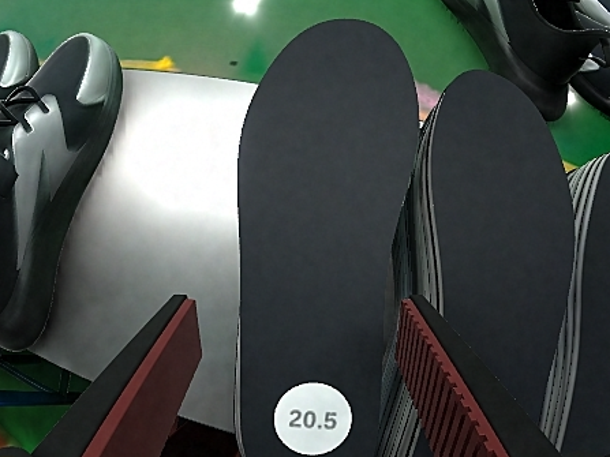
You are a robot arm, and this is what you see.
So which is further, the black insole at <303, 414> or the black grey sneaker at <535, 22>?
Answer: the black grey sneaker
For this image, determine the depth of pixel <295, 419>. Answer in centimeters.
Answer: 12.6 cm
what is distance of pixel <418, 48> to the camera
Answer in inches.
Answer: 11.7 in
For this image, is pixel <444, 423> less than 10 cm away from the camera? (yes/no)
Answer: yes
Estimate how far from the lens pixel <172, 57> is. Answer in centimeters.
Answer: 29.3 cm
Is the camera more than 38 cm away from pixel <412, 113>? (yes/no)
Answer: no
